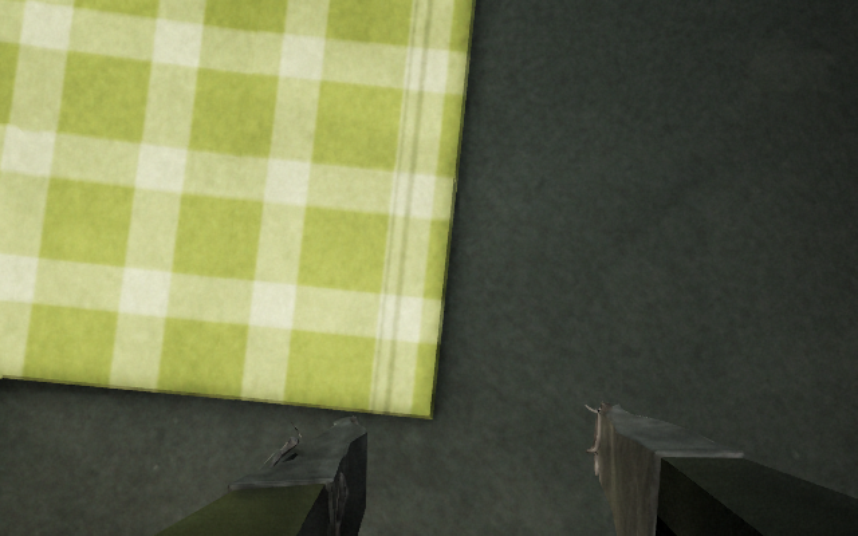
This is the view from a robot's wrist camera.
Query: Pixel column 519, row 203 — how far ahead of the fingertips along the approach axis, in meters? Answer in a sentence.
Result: Depth-wise, along the approach, pixel column 519, row 203 lies in front of the fingers by 0.145 m.
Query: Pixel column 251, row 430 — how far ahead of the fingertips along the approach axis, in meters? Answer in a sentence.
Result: Depth-wise, along the approach, pixel column 251, row 430 lies in front of the fingers by 0.108 m.
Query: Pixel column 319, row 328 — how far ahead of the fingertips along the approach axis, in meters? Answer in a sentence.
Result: Depth-wise, along the approach, pixel column 319, row 328 lies in front of the fingers by 0.120 m.
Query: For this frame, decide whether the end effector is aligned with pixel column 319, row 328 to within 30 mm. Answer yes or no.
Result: No
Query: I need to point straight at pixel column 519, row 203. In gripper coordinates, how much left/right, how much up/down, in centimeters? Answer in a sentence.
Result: To center pixel column 519, row 203 on the tool axis, the gripper moves 2.5 cm right and 1.6 cm down.
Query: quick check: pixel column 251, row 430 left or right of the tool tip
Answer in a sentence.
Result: Pixel column 251, row 430 lies to the gripper's left.
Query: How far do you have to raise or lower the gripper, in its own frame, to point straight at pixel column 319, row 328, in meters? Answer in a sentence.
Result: The up/down move of the end effector in its own frame that lines it up with pixel column 319, row 328 is 0.048 m down.
